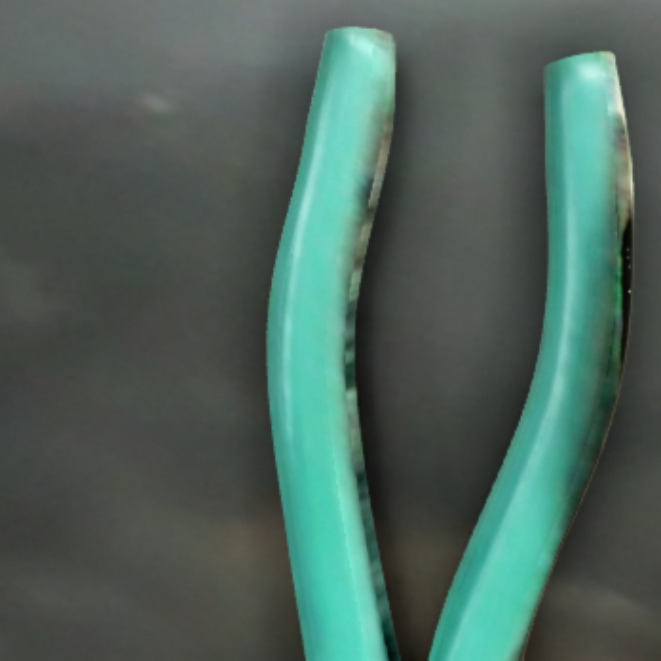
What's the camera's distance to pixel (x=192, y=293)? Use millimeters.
152 mm

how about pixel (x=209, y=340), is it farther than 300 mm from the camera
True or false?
false

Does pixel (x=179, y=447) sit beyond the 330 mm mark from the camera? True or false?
false

